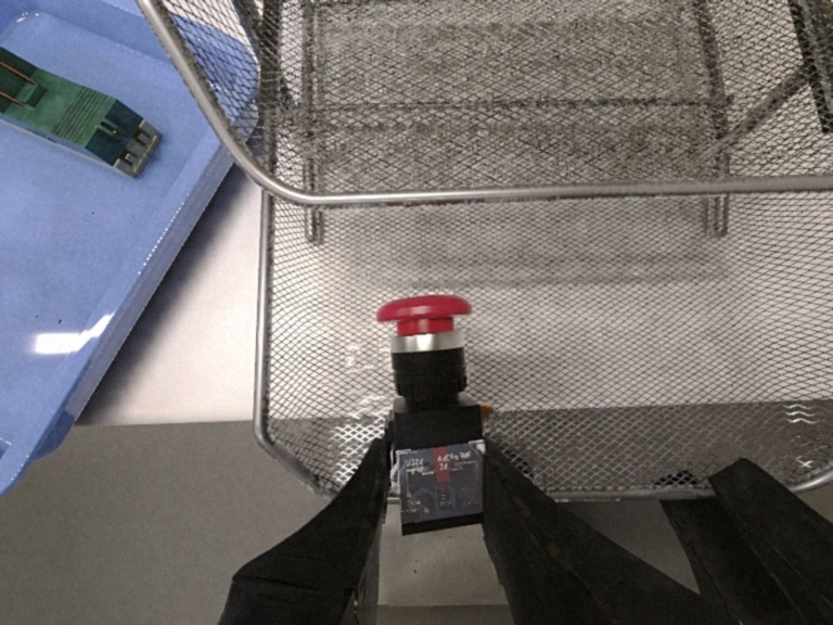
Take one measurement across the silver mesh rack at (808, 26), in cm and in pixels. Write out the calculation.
Actual size ≈ 27.3 cm
Edge pixels: (259, 250), (828, 250)
Apparent size = 828 − 259 = 569 px
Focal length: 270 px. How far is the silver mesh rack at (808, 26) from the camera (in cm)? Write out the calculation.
Depth = focal length × actual size ÷ apparent size = 270 × 27.3 ÷ 569 = 13.0 cm
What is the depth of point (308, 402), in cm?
17.7
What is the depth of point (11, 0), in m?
0.21
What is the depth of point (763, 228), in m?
0.19
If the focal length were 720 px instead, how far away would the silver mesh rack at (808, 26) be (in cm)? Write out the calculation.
Depth = focal length × actual size ÷ apparent size = 720 × 27.3 ÷ 569 = 34.5 cm
